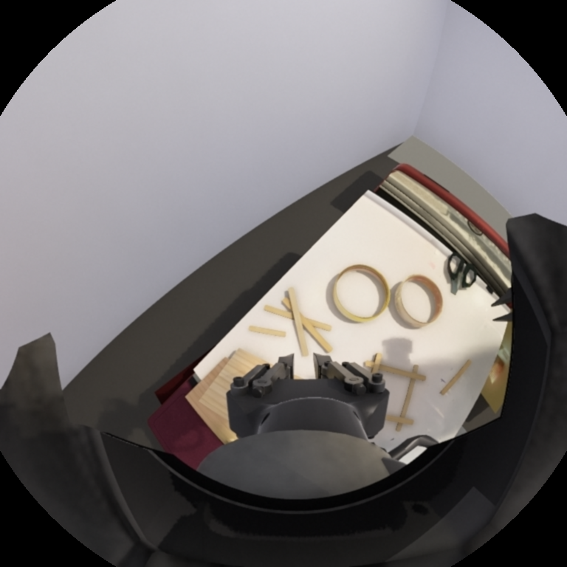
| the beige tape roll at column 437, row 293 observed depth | 13.4 inches. |
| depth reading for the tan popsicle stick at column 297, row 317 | 13.8 inches. |
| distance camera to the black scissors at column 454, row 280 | 14.2 inches. |
